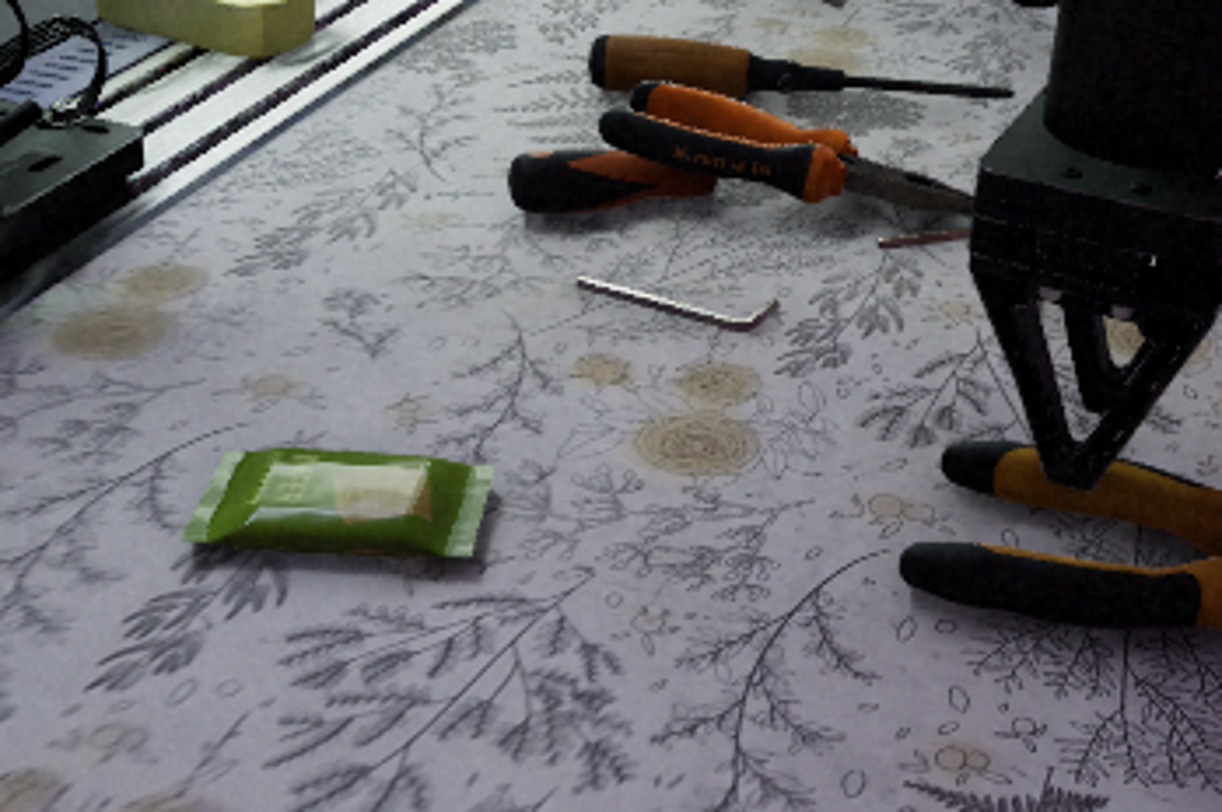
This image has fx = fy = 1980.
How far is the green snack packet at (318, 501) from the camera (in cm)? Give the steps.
Physical size ≈ 8.0 cm
Edge pixels: (203, 495), (482, 511)
Size in the image = √((482 - 203)² + (511 - 495)²) = 279 px
Distance = focal length · physical size / size in the image = 1980 · 8.0 / 279 = 56.8 cm
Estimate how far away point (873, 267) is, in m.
0.735
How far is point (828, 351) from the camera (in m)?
0.675
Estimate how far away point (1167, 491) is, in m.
0.576
